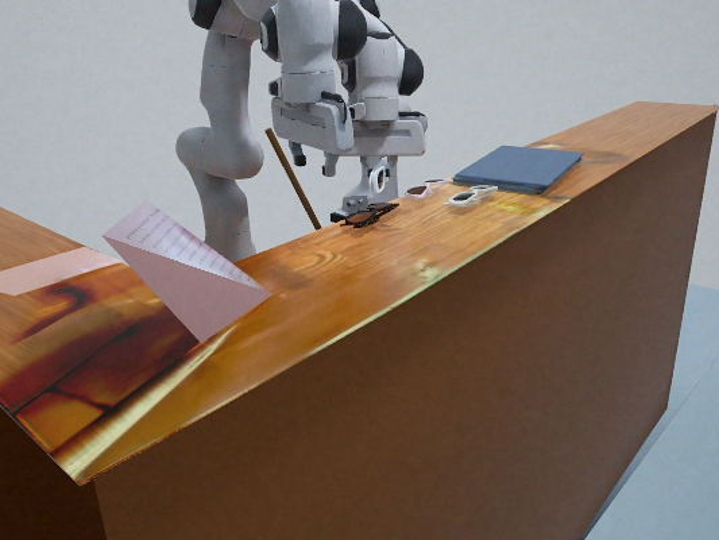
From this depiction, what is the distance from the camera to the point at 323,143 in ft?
3.618

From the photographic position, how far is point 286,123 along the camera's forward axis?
118.2 cm

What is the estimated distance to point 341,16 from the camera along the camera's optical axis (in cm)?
114.8

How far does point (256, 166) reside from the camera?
157.0 centimetres

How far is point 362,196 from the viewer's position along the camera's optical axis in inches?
84.15

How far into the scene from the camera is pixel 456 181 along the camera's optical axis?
5.652 feet

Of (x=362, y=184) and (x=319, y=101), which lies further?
(x=362, y=184)

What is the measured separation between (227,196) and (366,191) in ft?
1.954

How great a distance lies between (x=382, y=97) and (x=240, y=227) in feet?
1.606

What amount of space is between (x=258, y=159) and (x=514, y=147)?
30.51 inches

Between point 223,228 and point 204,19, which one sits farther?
point 223,228

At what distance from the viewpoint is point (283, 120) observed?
118.7cm

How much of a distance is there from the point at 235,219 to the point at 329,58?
0.649 meters

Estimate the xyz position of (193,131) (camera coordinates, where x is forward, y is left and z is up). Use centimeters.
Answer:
(163.3, 39.5, 32.9)

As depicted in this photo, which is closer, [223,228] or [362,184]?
[223,228]

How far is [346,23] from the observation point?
1150mm

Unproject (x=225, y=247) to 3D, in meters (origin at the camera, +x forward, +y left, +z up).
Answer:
(1.670, 0.325, 0.054)
